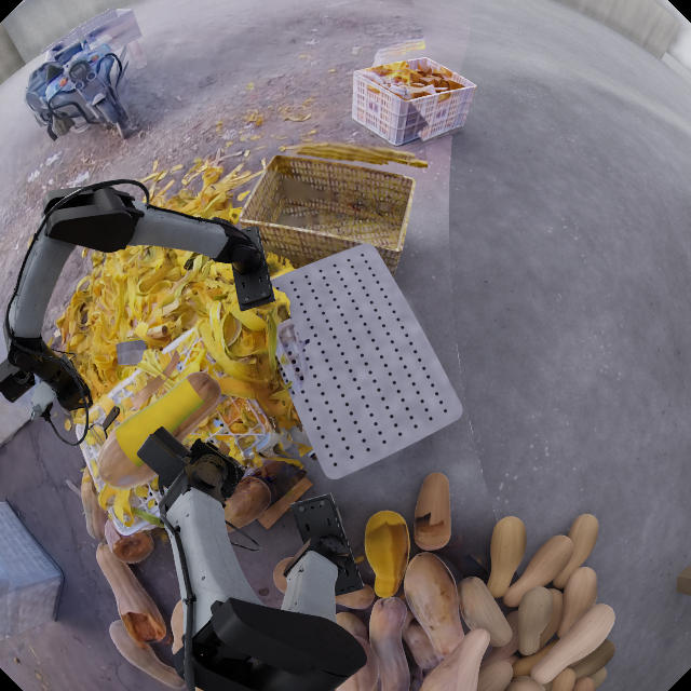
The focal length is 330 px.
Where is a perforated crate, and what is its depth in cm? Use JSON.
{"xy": [379, 408], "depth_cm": 68.9}
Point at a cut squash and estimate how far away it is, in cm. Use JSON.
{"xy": [135, 606], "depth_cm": 62.6}
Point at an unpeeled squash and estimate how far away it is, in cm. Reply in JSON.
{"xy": [428, 592], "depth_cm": 64.9}
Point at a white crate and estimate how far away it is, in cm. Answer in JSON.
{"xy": [404, 96], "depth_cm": 107.6}
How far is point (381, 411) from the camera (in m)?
0.687
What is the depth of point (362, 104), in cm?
123.9
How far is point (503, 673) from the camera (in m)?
0.460
